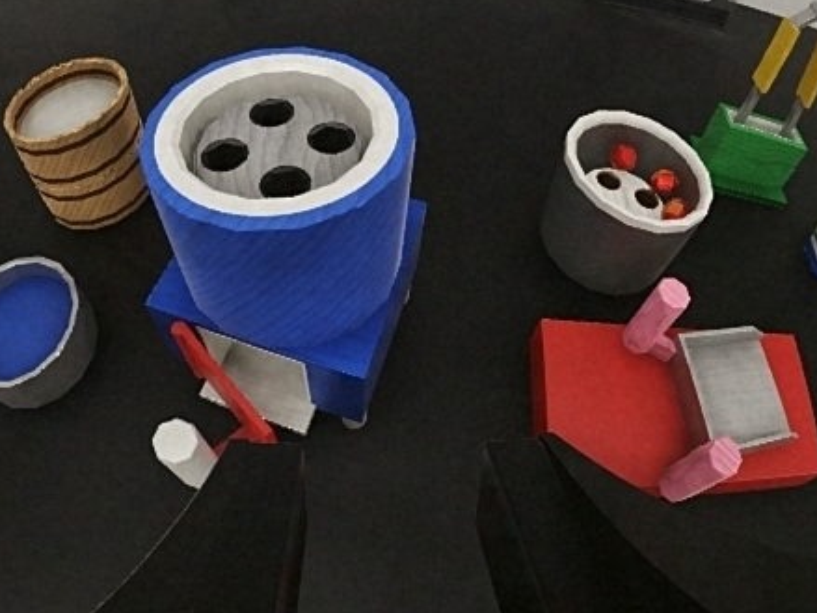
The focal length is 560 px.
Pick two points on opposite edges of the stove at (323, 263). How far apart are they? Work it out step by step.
Actual span ≈ 10.0 cm
Edge pixels: (164, 271), (416, 259)
Apparent span = √((416 − 164)² + (271 − 259)²) = 252 px
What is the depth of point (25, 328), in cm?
24.5
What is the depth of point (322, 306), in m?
0.18
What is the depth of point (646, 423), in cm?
21.9
